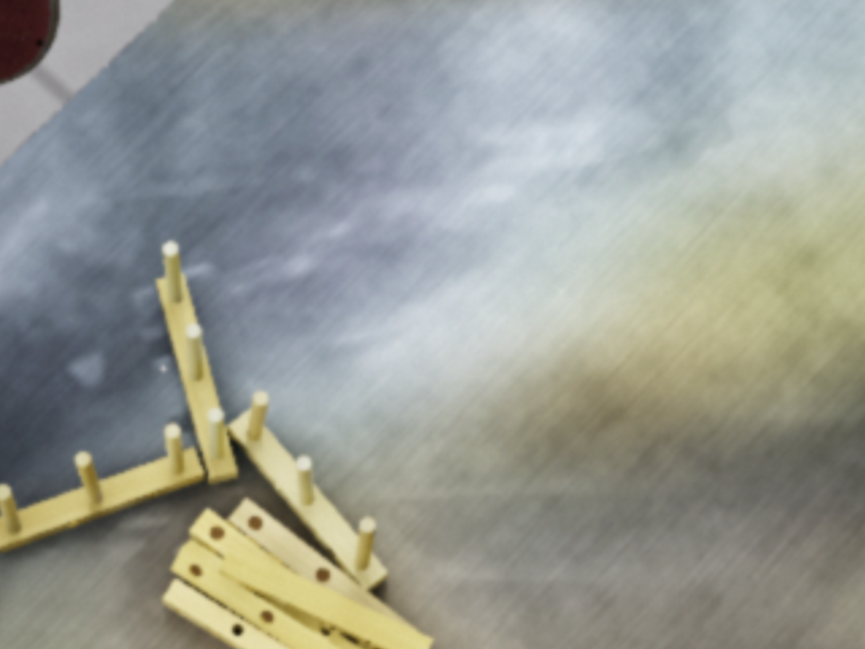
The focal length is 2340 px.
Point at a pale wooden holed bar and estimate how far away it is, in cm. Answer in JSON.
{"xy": [317, 647], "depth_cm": 141.2}
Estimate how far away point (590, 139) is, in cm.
154.8
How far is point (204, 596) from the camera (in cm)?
142.4
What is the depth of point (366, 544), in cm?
138.1
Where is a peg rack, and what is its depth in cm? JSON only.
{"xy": [201, 396], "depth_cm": 146.5}
